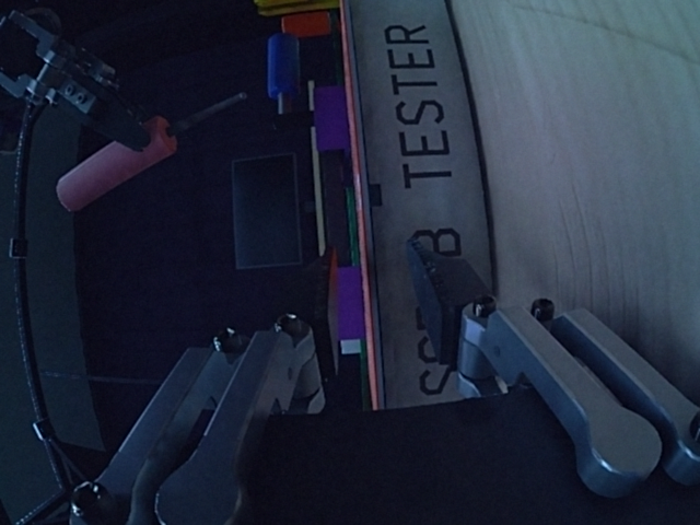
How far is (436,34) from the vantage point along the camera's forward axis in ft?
0.51

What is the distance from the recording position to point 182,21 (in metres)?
1.11

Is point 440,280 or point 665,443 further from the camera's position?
point 440,280

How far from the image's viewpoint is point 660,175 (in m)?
0.05

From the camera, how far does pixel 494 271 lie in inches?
6.14

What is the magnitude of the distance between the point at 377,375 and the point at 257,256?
1.60m

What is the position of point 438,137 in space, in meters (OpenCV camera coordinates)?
(0.041, -0.058, 0.156)

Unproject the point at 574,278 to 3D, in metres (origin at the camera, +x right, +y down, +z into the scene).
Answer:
(0.065, 0.005, 0.091)

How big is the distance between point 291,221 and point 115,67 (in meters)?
1.12

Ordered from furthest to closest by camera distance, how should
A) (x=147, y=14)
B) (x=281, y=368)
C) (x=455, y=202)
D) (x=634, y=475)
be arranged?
1. (x=147, y=14)
2. (x=455, y=202)
3. (x=281, y=368)
4. (x=634, y=475)

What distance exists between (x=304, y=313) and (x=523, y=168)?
92 millimetres

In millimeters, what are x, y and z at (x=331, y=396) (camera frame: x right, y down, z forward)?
(-89, 659, 1686)

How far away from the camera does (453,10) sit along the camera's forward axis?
6.07 inches

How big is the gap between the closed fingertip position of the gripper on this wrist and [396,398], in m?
0.07

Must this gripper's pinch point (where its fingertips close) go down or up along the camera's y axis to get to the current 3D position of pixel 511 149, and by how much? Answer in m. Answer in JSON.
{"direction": "up", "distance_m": 0.041}

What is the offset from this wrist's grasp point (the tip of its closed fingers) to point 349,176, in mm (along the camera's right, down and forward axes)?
(-9, -70, 160)

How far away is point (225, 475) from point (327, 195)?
179 millimetres

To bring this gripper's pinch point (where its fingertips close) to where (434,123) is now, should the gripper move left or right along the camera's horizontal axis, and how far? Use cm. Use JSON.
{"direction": "right", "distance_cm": 3.1}

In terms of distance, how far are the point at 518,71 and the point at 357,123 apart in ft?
0.21

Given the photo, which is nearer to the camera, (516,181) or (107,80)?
(516,181)

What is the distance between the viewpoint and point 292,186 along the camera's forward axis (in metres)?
1.67

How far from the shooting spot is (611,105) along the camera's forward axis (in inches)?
2.49

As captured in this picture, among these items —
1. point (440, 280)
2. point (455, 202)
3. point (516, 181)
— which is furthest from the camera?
point (455, 202)

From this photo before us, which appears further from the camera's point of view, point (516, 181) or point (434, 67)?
point (434, 67)

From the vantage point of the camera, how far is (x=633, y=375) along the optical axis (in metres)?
0.04

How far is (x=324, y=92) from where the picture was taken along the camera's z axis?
198 millimetres

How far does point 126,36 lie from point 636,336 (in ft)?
5.69
